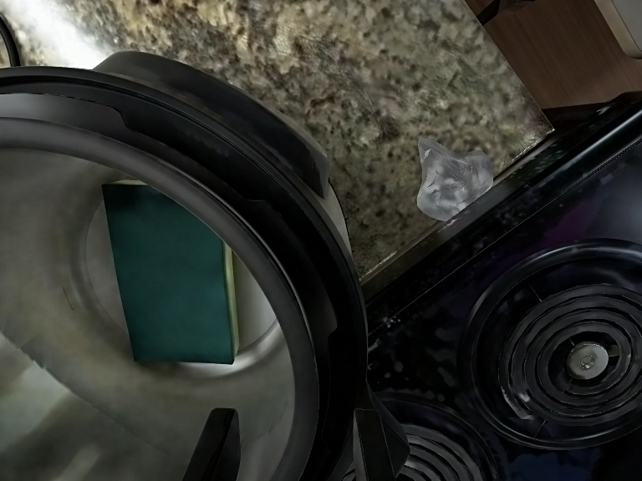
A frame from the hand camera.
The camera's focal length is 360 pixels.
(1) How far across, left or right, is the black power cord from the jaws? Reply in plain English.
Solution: My estimate is 24.0 cm to the left.
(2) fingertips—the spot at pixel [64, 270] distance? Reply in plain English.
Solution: Roughly 23.1 cm.
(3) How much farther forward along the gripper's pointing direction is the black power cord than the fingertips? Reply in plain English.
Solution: Around 23.0 cm forward.
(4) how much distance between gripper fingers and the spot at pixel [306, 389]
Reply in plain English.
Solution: Around 2.2 cm to the spot at pixel [306, 389].
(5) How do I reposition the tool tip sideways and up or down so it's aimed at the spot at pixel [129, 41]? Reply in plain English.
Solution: 14.8 cm to the left and 16.3 cm up should do it.
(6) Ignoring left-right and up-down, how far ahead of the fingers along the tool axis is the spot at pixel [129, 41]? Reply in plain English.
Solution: Around 23.5 cm forward.
